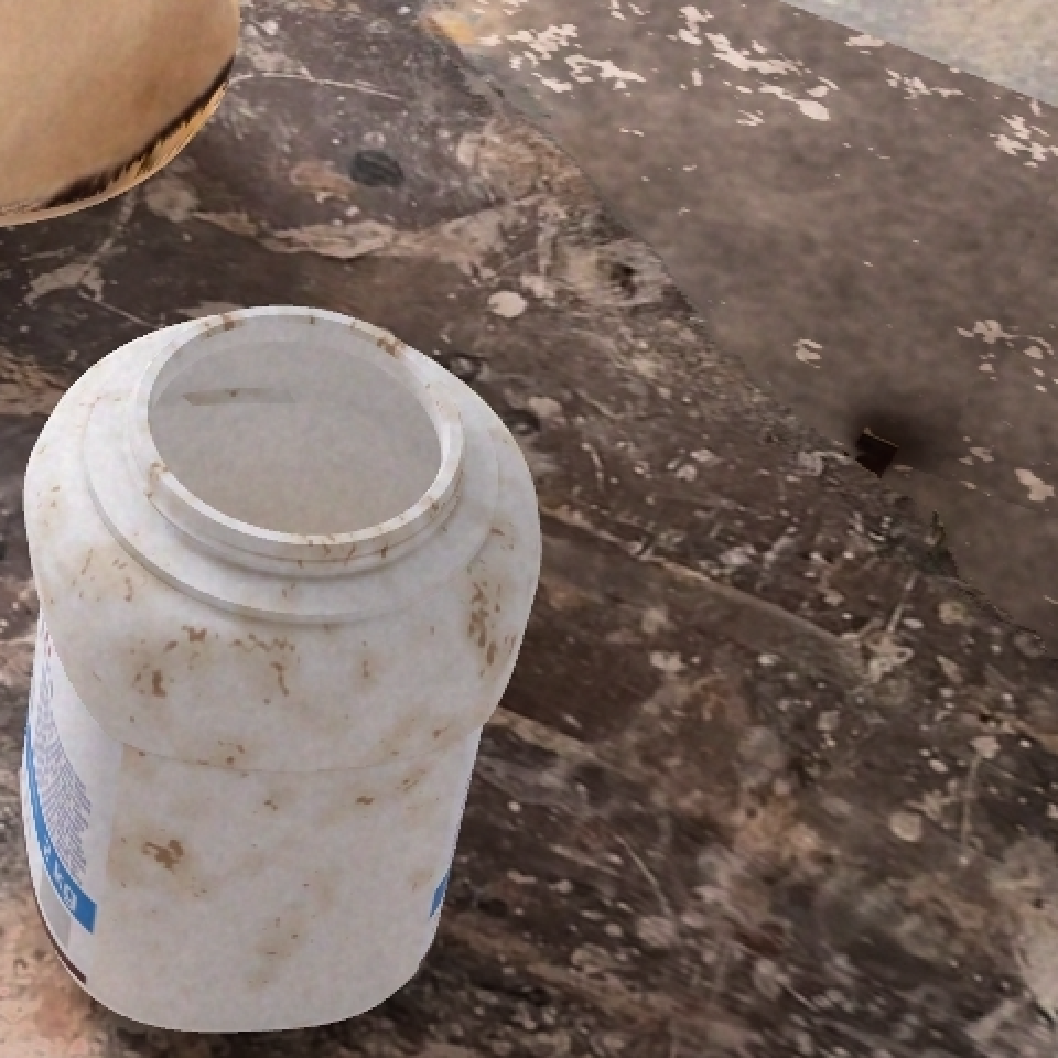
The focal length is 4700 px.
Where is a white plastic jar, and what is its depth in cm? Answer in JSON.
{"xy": [208, 785], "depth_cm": 116.3}
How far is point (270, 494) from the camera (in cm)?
126.7
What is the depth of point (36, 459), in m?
1.175
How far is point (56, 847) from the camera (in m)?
1.223
